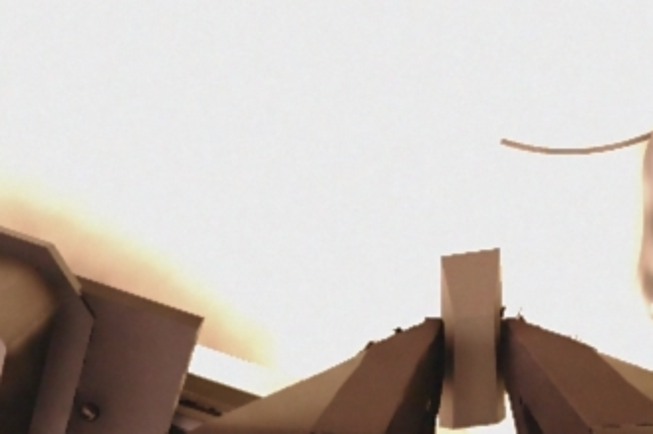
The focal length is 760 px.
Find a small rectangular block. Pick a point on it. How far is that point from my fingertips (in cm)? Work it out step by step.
Where the fingertips would meet: at (472, 338), depth ≈ 16.1 cm
Small rectangular block: at (477, 337), depth ≈ 15.1 cm
Forward = object depth − fingertip depth = 15.1 − 16.1 = -1.0 cm
Right of the fingertips ≈ 0.0 cm
Down from the fingertips ≈ -0.1 cm
Distance = √(forward² + right² + down²) = √((-1.0)² + 0.0² + (-0.1)²) = 1.0 cm
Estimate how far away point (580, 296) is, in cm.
35.5
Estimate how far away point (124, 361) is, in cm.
30.8
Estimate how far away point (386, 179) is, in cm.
33.2
